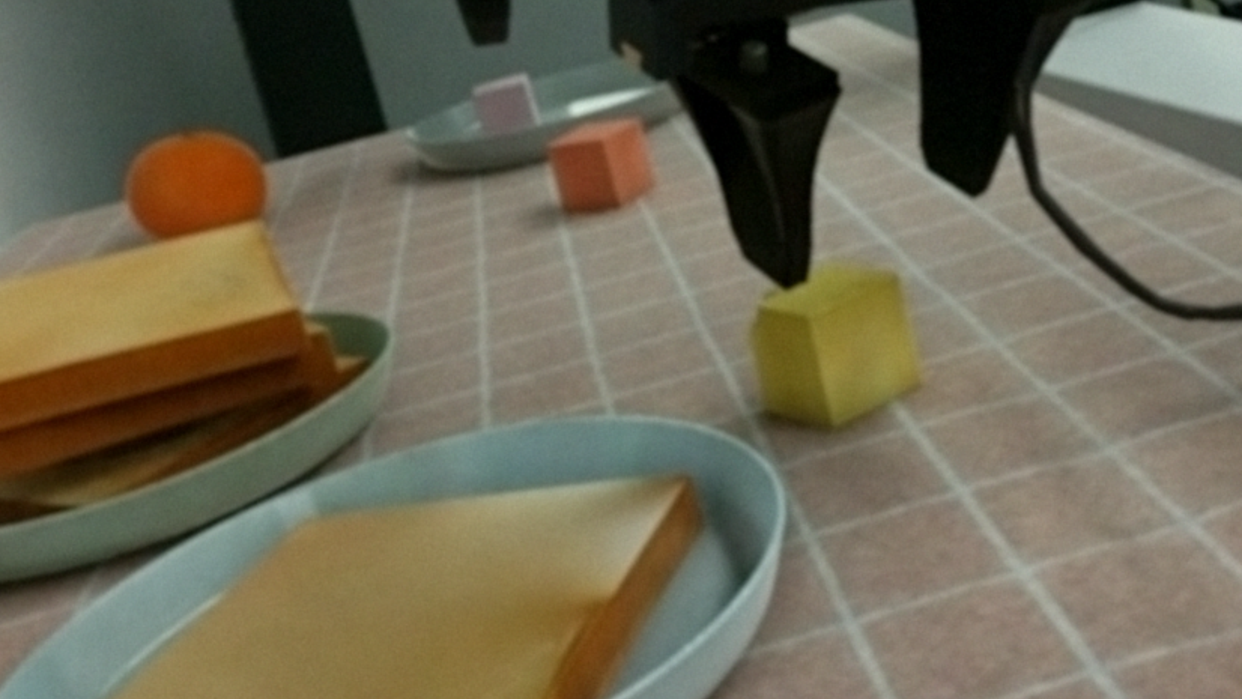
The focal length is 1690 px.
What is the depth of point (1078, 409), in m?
0.446
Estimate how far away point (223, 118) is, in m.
2.045
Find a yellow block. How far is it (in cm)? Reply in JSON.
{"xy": [832, 354], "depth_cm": 46.9}
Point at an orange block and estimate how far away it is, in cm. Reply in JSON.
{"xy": [621, 158], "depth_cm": 79.9}
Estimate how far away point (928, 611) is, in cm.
36.1
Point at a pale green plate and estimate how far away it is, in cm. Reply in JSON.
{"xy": [244, 477], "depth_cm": 50.7}
